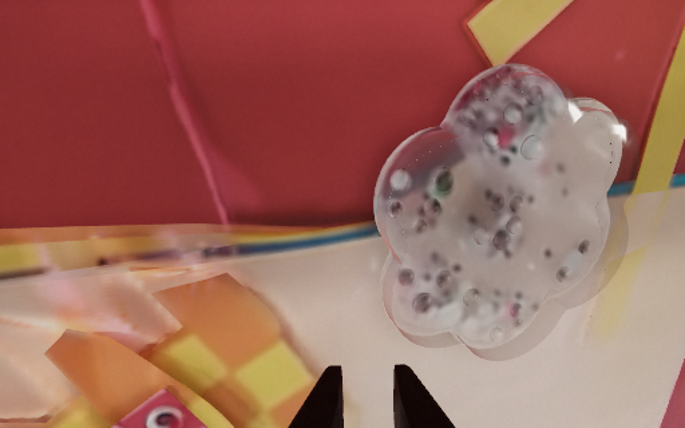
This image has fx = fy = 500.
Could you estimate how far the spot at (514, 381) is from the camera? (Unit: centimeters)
Around 21.2 cm.
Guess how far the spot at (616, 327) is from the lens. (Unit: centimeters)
Around 21.9 cm.
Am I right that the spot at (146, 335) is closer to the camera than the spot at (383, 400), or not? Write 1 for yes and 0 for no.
1
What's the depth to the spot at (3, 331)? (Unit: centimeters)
Around 13.5 cm.
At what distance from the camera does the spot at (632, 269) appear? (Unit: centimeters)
Around 21.0 cm.
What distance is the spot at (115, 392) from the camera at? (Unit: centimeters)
Around 14.8 cm.
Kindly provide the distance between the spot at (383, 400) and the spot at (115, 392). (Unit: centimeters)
Around 9.5 cm.
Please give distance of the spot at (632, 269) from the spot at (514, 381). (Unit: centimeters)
Around 6.8 cm.
